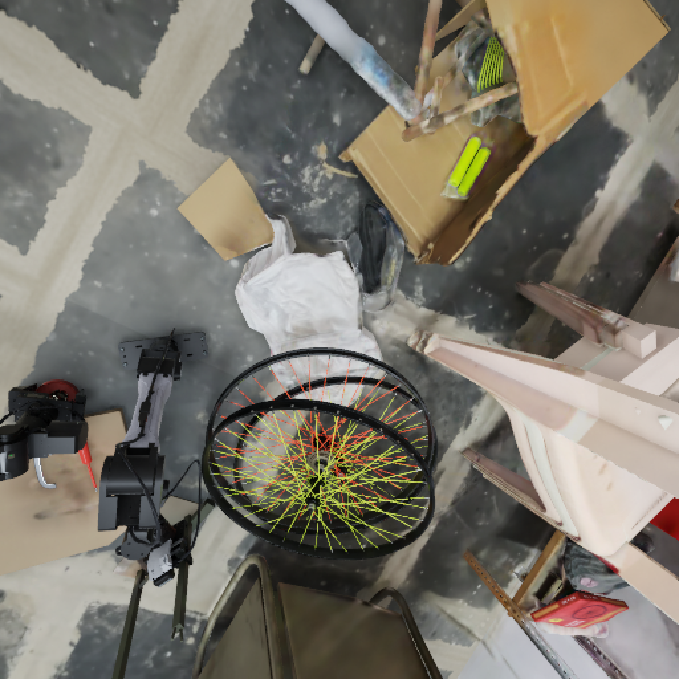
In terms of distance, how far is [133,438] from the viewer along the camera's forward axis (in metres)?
0.682

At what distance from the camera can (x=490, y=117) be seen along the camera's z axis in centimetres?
98.8

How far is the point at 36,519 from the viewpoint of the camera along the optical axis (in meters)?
0.954

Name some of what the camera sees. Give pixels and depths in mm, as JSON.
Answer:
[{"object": "dark green metal stand", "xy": [135, 566], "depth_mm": 1080}, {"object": "plastic chair", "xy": [580, 474], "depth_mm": 752}, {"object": "crumpled white sheet material", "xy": [307, 307], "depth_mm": 940}, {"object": "tan cardboard sheet", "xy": [214, 203], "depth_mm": 928}, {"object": "red packet", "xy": [572, 606], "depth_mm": 1148}, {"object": "black bicycle wheel", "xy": [364, 419], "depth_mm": 810}]

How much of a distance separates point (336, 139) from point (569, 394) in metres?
0.797

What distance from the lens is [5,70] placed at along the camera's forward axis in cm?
76.4

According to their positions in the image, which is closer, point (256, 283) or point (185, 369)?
point (256, 283)

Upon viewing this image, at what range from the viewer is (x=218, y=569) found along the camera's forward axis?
1168mm

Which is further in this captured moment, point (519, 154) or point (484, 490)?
point (484, 490)

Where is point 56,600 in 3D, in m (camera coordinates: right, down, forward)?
(-0.765, 0.704, 1.041)

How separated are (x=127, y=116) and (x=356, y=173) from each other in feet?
1.764

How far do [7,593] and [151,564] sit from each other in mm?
496

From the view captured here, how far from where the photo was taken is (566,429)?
0.699 metres

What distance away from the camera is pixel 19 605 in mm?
1014

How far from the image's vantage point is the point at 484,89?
0.959 metres

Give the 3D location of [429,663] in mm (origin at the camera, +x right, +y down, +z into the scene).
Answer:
(249, 901, 1070)

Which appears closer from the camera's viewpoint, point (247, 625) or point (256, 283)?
point (256, 283)

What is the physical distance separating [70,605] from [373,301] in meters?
1.175
